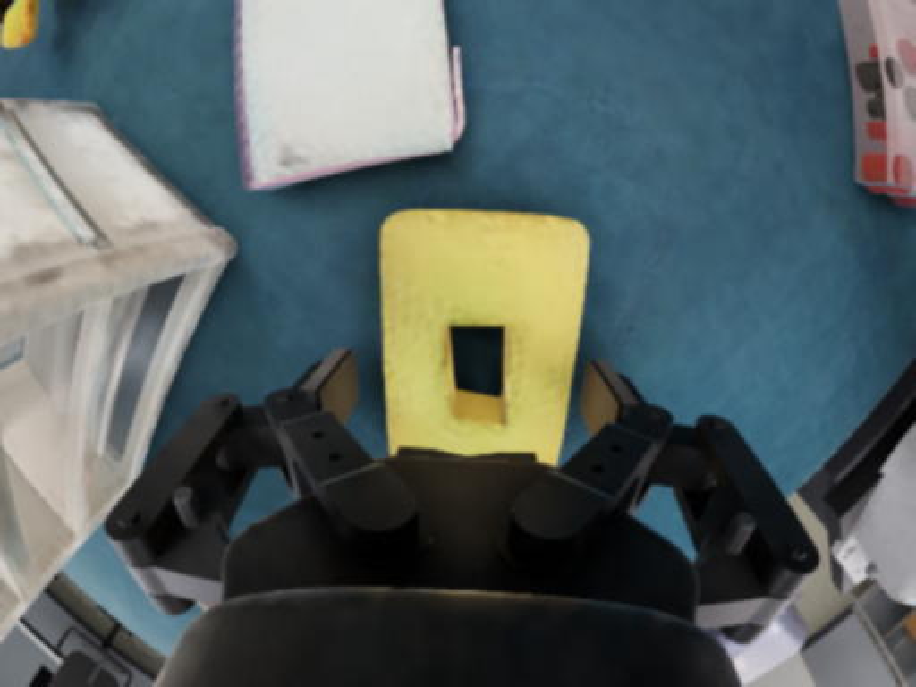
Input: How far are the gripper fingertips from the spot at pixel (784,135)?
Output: 183 millimeters
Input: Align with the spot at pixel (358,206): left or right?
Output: left
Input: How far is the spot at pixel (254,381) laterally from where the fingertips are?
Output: left 105 millimeters
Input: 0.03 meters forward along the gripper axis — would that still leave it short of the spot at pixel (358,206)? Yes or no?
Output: no
